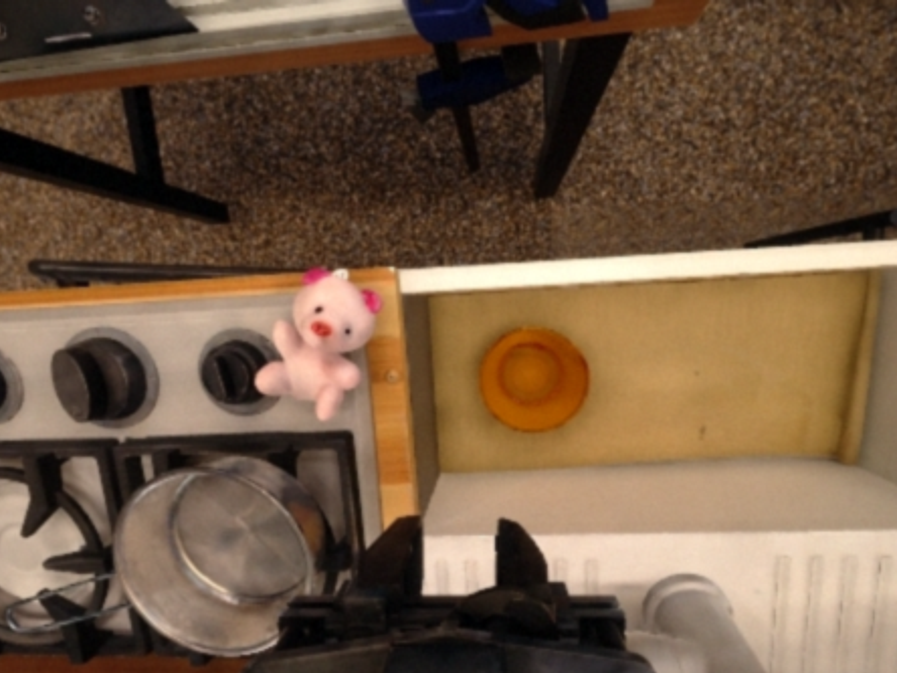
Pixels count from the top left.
Should the TCP slide left or right to align with the silver metal pan at (217, 593)? Reply in plain English.

Should be left.

Should the TCP slide left or right to align with the pink stuffed pig at (320, 372)? Reply in plain English.

Should be left.

Should the TCP slide left or right to align with the orange bowl at (536, 399)? Reply in plain English.

Should be right.

